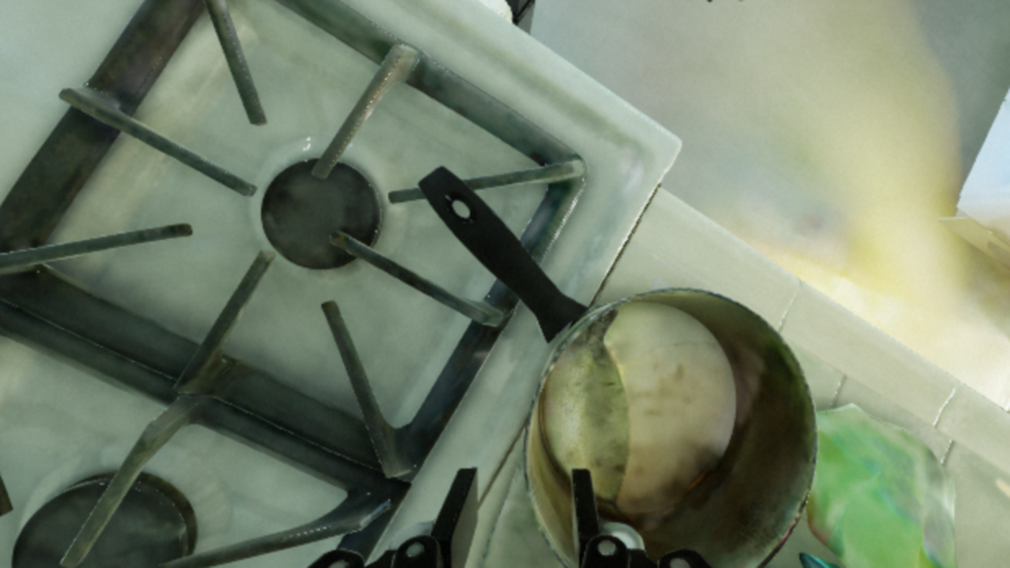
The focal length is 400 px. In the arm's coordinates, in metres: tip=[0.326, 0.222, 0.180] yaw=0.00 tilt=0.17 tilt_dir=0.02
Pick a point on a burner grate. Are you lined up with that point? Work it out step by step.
Burner grate: pixel (376, 501)
Where the gripper would land: (510, 388)
Gap right in the picture ~ -0.078 m
Gap up in the picture ~ -0.055 m
Picture right, in the arm's axes = (cos(yaw), sin(yaw)) = (cos(0.00), sin(0.00)) = (1.000, 0.000)
Picture up, in the arm's axes = (-sin(yaw), cos(yaw)) = (0.000, 1.000)
Move = gap right * picture right + gap up * picture up = -0.078 * (1.000, 0.000) + (-0.055) * (0.000, 1.000) = (-0.078, -0.055) m
New position = tip + move = (0.326, 0.222) + (-0.078, -0.055) = (0.248, 0.167) m
Length of the move = sqrt((-0.078)**2 + (-0.055)**2) = 0.095 m
Lined up (within 0.02 m)? 0.095 >= 0.02, so no
